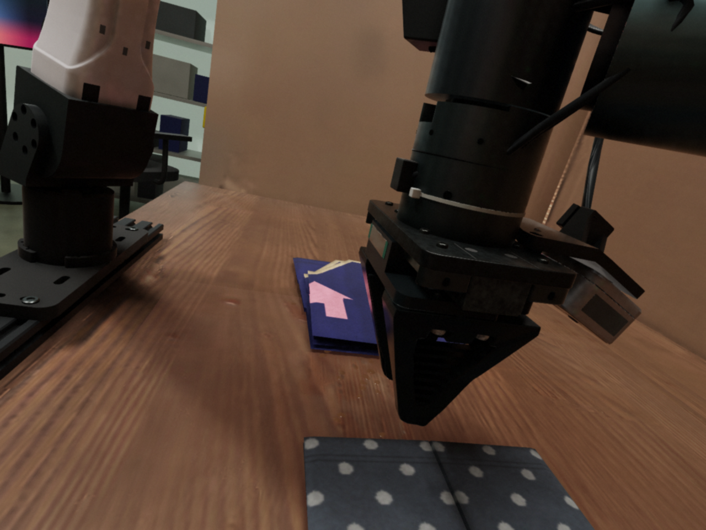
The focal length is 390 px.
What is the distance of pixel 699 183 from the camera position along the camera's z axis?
587mm

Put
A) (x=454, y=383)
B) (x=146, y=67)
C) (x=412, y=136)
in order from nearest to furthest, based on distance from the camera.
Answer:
(x=454, y=383) → (x=146, y=67) → (x=412, y=136)

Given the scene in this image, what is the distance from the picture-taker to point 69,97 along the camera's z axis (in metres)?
0.257

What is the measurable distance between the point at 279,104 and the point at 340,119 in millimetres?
132

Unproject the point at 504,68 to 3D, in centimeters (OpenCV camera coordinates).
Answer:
(5.6, -7.2, 14.5)

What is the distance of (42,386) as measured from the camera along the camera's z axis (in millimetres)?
236

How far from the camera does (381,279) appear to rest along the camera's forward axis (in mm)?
182

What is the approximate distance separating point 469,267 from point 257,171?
31.95 inches

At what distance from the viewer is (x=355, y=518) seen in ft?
0.625

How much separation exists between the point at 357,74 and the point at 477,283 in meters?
0.814

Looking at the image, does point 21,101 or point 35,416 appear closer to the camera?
point 35,416

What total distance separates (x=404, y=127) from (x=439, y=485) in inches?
31.88

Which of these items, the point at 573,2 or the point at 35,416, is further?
the point at 35,416

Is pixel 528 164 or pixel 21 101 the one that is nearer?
pixel 528 164

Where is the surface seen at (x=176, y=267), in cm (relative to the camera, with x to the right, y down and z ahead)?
(-19.5, 0.3, 43.7)

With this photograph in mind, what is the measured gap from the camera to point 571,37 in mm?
145

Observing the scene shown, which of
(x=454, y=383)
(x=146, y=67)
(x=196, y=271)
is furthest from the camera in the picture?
(x=196, y=271)

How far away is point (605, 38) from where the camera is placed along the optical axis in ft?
0.447

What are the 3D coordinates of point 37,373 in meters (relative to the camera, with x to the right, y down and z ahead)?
(-0.195, 0.067, 0.245)

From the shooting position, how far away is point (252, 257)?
52.0 centimetres

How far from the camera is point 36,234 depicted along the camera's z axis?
309mm

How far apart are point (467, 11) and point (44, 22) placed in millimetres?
282

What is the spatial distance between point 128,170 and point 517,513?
35.9 cm
